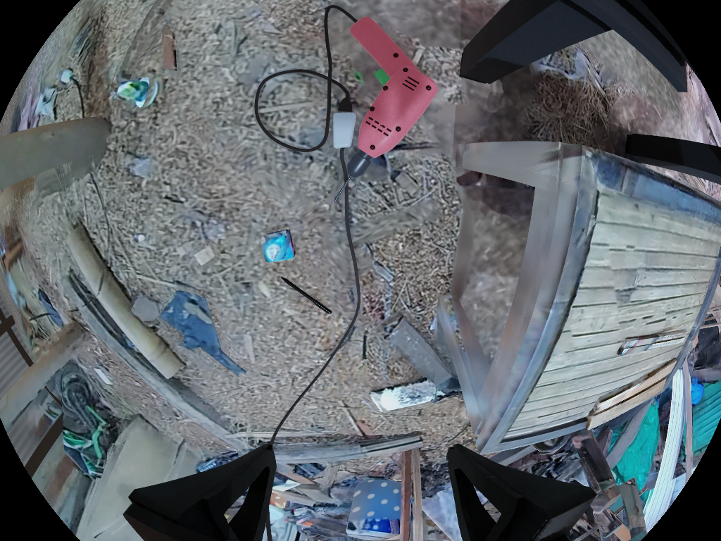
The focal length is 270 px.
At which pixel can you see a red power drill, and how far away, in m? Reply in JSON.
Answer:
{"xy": [401, 111], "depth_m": 0.346}

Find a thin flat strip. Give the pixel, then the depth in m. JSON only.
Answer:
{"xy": [656, 339], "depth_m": 0.179}

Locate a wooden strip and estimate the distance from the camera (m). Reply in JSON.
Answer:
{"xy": [614, 412], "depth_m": 0.222}

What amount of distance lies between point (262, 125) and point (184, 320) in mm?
543

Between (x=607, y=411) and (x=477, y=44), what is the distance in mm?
556

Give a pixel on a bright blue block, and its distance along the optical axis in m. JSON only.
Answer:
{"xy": [282, 243], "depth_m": 0.493}

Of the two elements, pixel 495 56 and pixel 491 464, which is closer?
pixel 491 464

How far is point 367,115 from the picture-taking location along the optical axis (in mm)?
365

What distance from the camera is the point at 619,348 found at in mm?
190

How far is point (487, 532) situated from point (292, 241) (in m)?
0.514

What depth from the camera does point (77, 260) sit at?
0.464 m

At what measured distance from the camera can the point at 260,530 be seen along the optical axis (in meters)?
0.074

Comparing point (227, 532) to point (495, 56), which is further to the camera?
point (495, 56)

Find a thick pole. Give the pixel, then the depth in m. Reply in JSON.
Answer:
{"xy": [166, 363], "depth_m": 0.642}

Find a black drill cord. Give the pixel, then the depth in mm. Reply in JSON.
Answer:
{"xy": [327, 41], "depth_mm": 342}

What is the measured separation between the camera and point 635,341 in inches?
7.15

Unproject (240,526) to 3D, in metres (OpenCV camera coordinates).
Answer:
(-0.053, 0.113, 0.071)

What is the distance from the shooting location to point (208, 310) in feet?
1.975

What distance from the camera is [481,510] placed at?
0.078 m

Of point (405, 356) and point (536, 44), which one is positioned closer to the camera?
point (536, 44)

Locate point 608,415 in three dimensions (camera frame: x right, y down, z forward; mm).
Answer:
(352, 205, 223)

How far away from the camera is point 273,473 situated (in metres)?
0.104

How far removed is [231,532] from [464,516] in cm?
9.7
